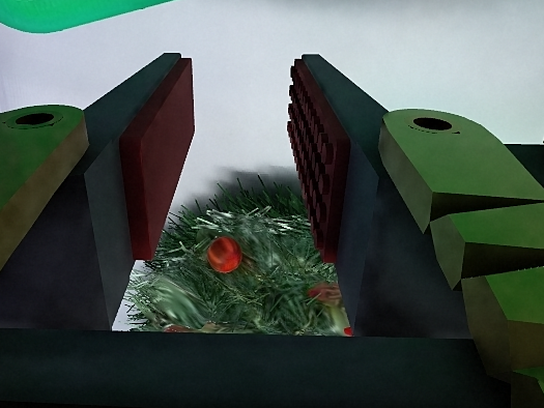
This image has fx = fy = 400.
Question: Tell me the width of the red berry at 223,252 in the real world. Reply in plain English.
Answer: I'd estimate 2.3 centimetres.

